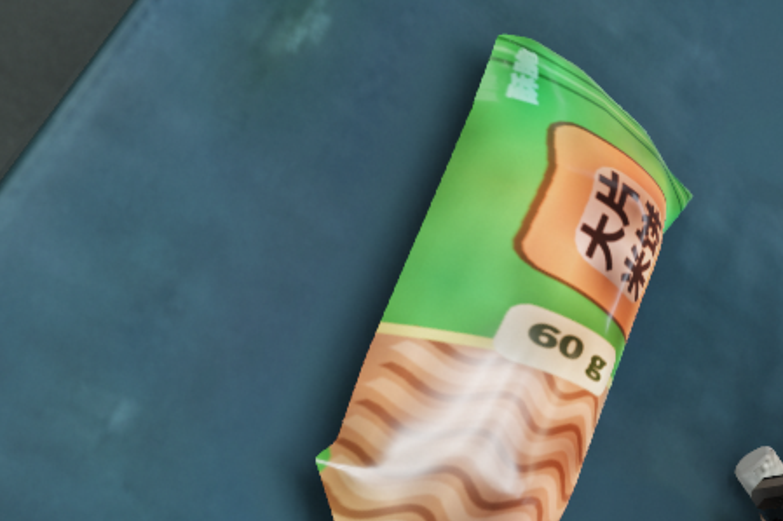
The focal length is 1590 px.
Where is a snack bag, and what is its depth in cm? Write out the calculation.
Position in the image: (450, 412)
Edges: (401, 272), (617, 364)
Apparent size = sqrt((617 - 401)^2 + (364 - 272)^2) = 235 px
Physical size ≈ 7.7 cm
Distance = focal length * physical size / apparent size = 1590 * 7.7 / 235 = 52.1 cm
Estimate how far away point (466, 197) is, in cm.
52.9
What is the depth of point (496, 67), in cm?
55.7
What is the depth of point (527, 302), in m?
0.509
